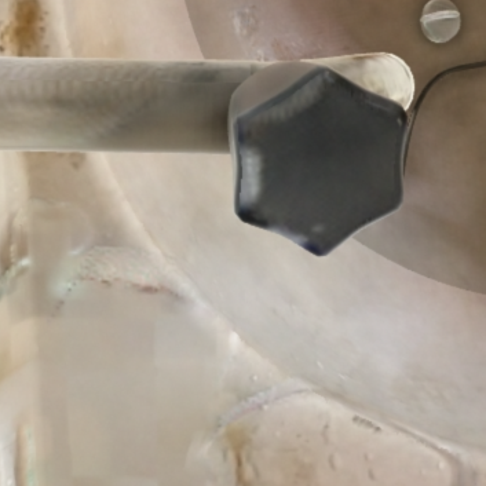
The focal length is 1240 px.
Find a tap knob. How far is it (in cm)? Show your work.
Pixel: (318, 131)
Edges: (309, 253), (320, 63)
Apparent span = √((320 − 309)² + (253 − 63)²) = 190 px
True span ≈ 3.1 cm
Distance from the camera = focal length × true span ÷ apparent span = 1240 × 3.1 ÷ 190 = 20.2 cm
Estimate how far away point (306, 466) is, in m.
0.560
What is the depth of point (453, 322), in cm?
64.6
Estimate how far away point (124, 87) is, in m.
0.228
